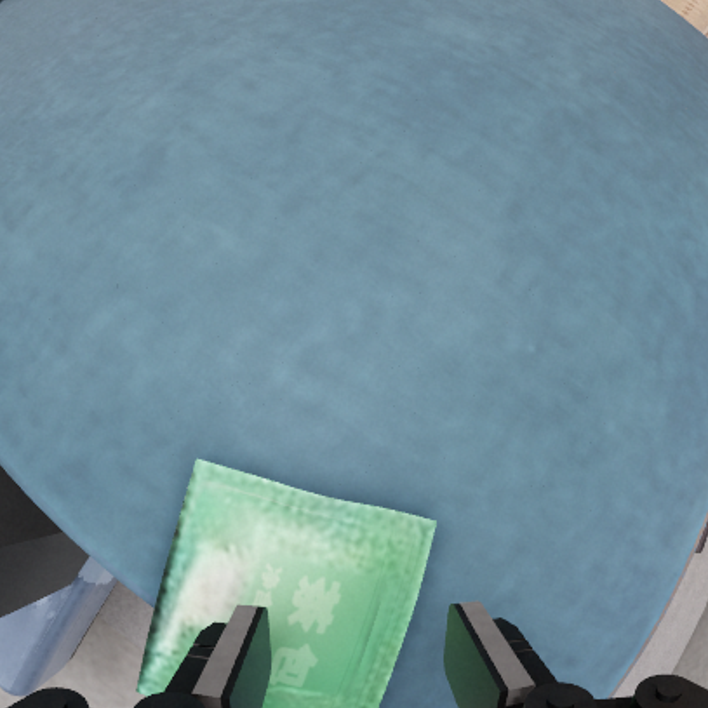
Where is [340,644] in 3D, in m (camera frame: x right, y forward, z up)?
(-0.004, 0.124, -0.097)

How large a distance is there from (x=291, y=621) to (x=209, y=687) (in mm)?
72

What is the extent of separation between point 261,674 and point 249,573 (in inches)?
1.93

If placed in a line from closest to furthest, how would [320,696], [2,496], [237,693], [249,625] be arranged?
[237,693] → [249,625] → [320,696] → [2,496]

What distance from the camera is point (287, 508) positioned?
138mm

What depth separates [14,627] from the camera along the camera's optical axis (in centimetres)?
44.3

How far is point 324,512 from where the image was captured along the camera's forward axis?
140 mm

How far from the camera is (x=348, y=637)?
0.411 ft

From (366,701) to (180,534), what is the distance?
0.09m

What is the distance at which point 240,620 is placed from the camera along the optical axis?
0.262 ft

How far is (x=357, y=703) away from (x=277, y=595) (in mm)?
57

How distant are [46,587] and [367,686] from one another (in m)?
0.50

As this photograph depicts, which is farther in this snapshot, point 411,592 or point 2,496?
point 2,496

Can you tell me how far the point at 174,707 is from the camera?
4.7 centimetres

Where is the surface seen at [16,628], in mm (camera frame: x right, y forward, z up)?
(-530, 442, -436)

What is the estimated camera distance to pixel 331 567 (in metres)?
0.13

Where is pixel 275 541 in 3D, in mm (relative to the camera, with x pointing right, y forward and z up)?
(-25, 130, -61)

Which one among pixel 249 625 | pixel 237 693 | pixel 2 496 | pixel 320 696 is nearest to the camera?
pixel 237 693

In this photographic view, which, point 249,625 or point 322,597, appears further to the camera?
point 322,597

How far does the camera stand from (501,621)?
0.275 feet

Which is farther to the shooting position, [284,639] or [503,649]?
[284,639]

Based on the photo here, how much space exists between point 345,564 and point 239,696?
0.07 m

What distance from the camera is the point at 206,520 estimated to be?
0.434 feet
